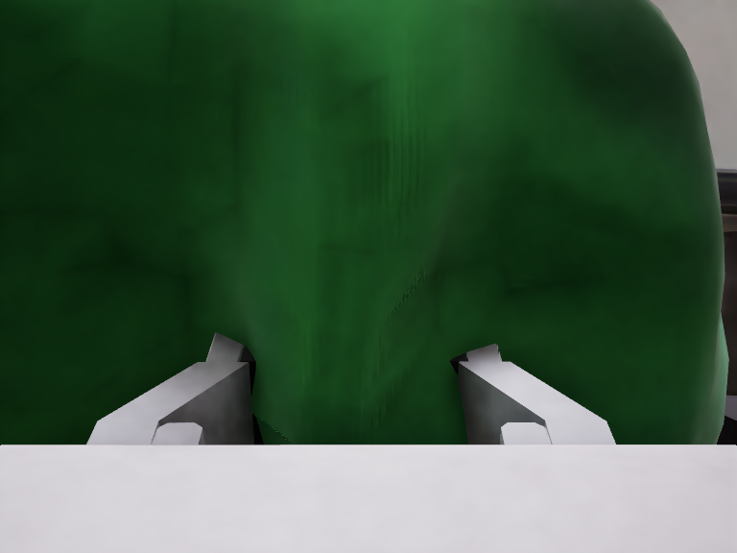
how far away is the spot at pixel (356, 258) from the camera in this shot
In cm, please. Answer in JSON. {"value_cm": 10.6}
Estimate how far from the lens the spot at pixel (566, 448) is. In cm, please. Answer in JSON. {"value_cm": 9.5}
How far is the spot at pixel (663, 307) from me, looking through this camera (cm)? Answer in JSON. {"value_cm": 14.1}
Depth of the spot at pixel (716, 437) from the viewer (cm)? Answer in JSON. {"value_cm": 16.8}
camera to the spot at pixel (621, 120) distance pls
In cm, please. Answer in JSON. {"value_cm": 13.9}
